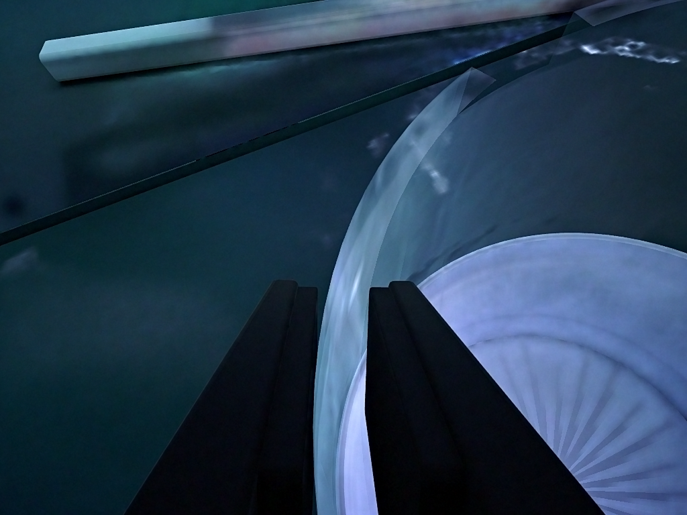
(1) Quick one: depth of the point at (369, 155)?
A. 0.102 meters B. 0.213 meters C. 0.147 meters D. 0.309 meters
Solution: D. 0.309 meters
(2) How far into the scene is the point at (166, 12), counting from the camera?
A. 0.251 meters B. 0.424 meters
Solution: B. 0.424 meters
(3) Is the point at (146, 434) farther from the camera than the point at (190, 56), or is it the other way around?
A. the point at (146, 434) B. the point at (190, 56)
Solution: B. the point at (190, 56)
